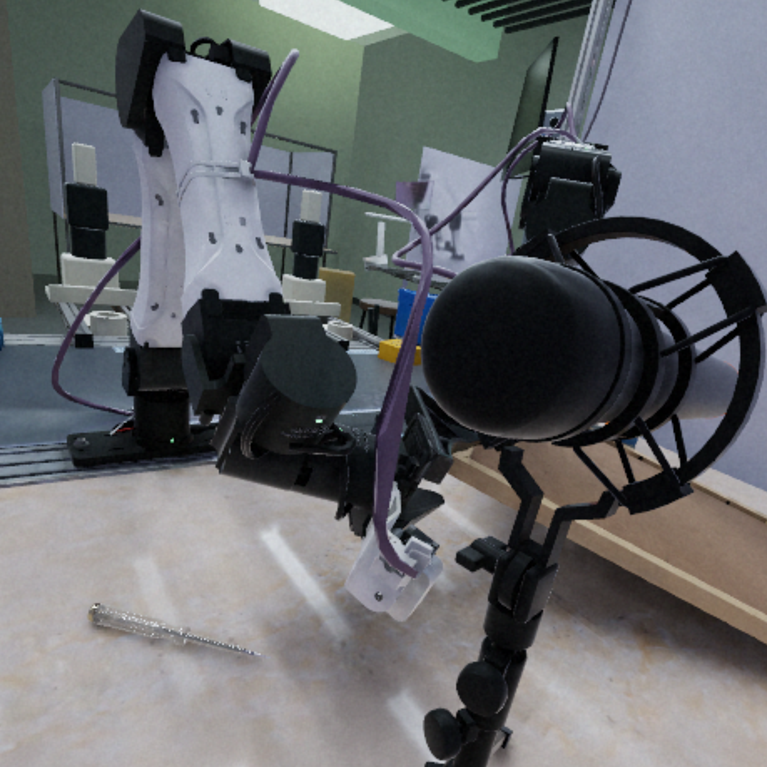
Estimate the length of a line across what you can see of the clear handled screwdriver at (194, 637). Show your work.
Physical size: about 13.7 cm
Endpoints: (88, 611), (270, 657)
Size in pixels = sqrt((270 - 88)^2 + (657 - 611)^2) = 188 px
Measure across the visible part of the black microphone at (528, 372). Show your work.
Physical size: about 4.2 cm
Endpoints: (515, 439), (550, 262)
Size in pixels = sqrt((550 - 515)^2 + (439 - 262)^2) = 180 px
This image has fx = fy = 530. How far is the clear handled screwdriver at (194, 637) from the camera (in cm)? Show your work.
Distance = focal length * physical size / size in pixels = 530 * 13.7 / 188 = 38.6 cm
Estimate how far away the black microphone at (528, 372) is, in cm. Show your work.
Distance = focal length * physical size / size in pixels = 530 * 4.2 / 180 = 12.4 cm
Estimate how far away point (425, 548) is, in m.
0.293
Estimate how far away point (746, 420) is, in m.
0.149
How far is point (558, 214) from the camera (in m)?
0.445
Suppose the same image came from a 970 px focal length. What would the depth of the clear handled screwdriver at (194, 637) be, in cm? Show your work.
Distance = focal length * physical size / size in pixels = 970 * 13.7 / 188 = 70.7 cm
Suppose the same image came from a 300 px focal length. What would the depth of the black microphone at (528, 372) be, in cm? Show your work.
Distance = focal length * physical size / size in pixels = 300 * 4.2 / 180 = 7.0 cm
